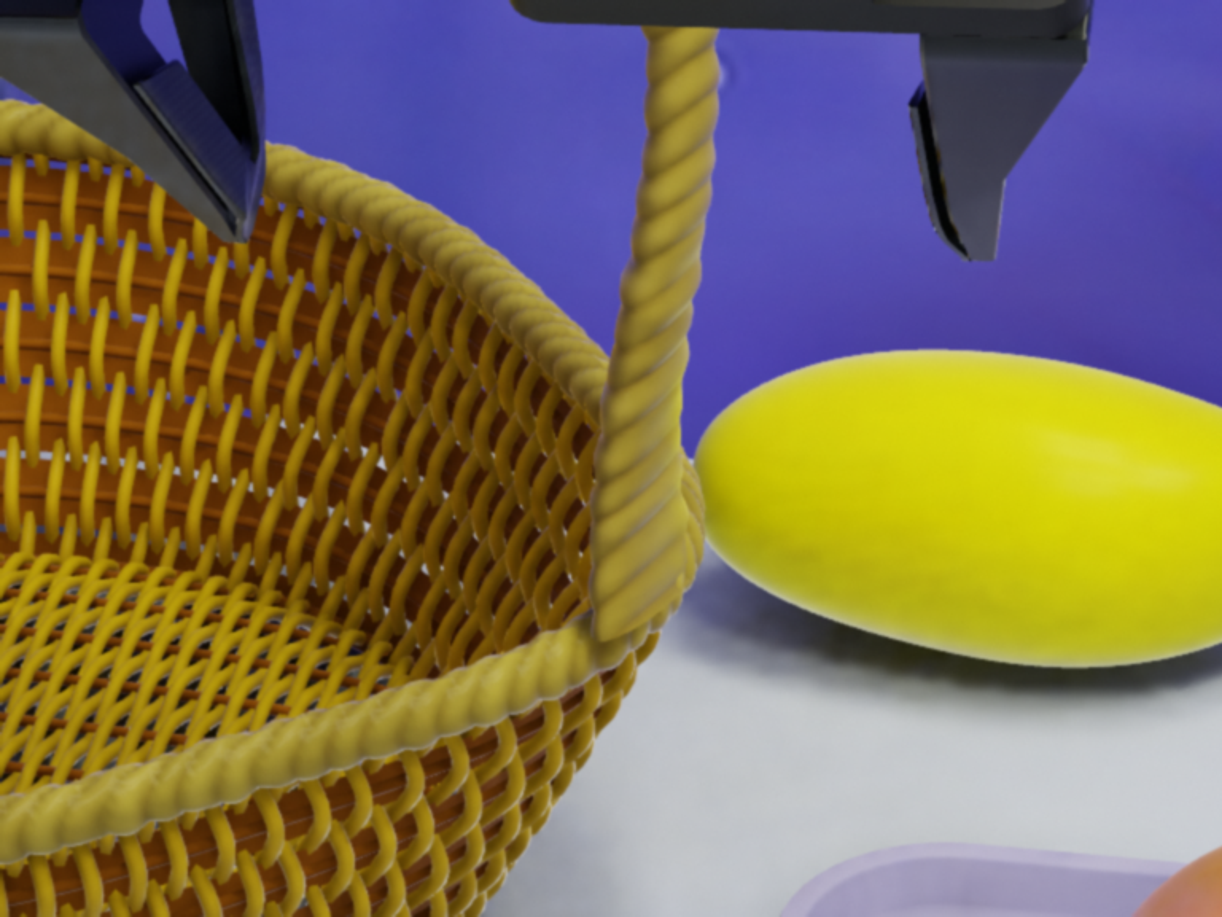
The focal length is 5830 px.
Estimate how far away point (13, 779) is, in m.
1.01
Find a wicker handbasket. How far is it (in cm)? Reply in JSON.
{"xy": [433, 734], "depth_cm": 89.8}
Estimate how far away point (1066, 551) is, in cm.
102.5
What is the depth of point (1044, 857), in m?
0.98
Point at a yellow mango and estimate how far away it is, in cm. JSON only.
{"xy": [966, 545], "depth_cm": 102.8}
